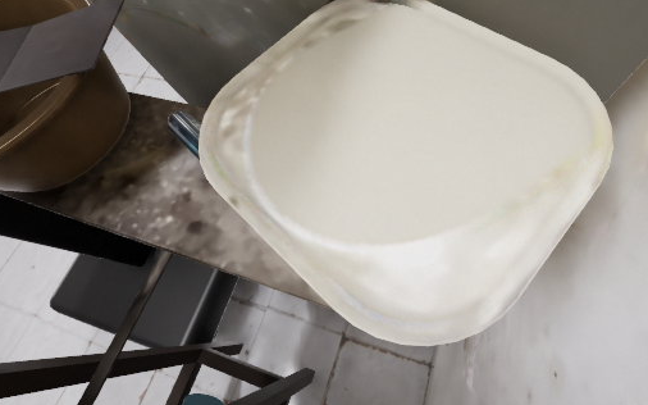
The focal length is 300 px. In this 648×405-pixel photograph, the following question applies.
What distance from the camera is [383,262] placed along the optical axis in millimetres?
126

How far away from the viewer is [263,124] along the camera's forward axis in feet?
0.559

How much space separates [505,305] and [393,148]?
0.280ft

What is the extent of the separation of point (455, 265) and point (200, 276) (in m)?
1.031

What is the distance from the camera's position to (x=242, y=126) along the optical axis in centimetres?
17.3

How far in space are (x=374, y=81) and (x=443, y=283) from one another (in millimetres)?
115

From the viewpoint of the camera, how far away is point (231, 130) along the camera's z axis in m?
0.174

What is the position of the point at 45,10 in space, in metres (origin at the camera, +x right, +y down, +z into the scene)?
(-0.224, -0.158, 0.281)

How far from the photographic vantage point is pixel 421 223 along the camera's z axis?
0.128 m

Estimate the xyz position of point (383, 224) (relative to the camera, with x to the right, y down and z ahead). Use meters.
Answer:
(0.029, 0.010, 0.132)

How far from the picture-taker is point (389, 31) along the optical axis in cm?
17.7

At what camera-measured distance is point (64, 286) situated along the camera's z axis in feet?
3.726

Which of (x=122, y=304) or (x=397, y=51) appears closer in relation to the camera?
(x=397, y=51)

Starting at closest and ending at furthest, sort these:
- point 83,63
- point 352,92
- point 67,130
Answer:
point 352,92 < point 83,63 < point 67,130

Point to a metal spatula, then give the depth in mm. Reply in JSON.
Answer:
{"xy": [5, 53], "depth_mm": 263}

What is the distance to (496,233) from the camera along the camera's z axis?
119 mm

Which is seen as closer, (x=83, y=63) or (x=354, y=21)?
(x=354, y=21)

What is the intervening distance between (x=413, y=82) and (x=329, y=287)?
0.117m
